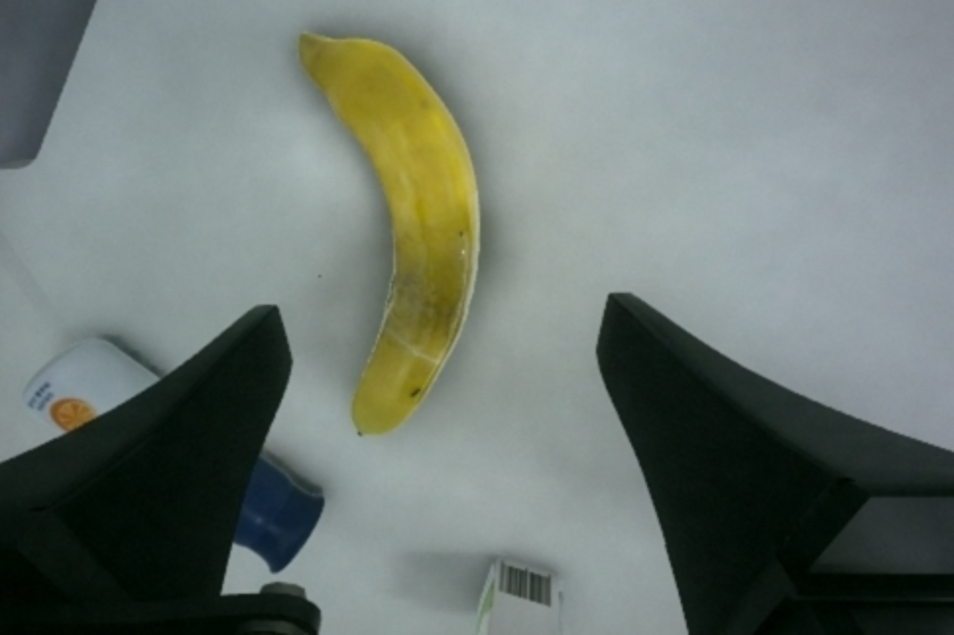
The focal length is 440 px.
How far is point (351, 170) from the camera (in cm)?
18.3
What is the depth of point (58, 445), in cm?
6.8
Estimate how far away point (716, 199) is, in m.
0.158
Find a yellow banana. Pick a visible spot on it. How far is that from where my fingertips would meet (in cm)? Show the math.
Where the fingertips would meet: at (442, 326), depth ≈ 12.1 cm
Yellow banana: at (425, 264), depth ≈ 15.9 cm
Ahead = object depth - fingertip depth = 15.9 - 12.1 = 3.8 cm
Right of the fingertips ≈ -0.6 cm
Down from the fingertips ≈ -1.9 cm
Straight-line distance = sqrt(ahead^2 + right^2 + down^2) = sqrt(3.8^2 + (-0.6)^2 + (-1.9)^2) = 4.3 cm
